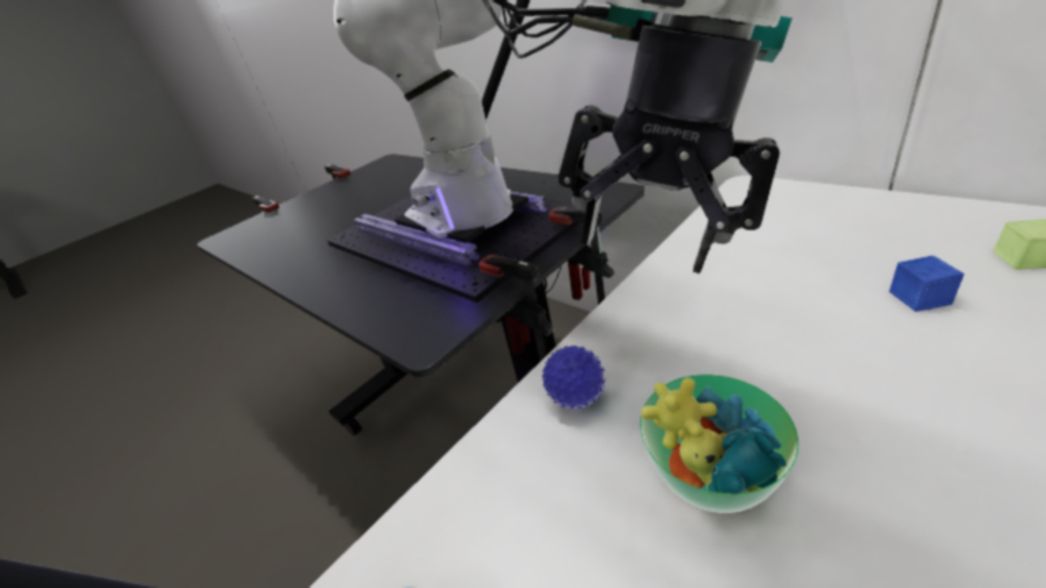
estimated 3D distance, the purple ball @ x=578, y=387 to the yellow microbe-shaped toy @ x=669, y=410:
13.3 cm
the purple ball measured width:
8.0 cm
farther of the blue cube @ x=933, y=291 and the yellow microbe-shaped toy @ x=669, y=410:
the blue cube
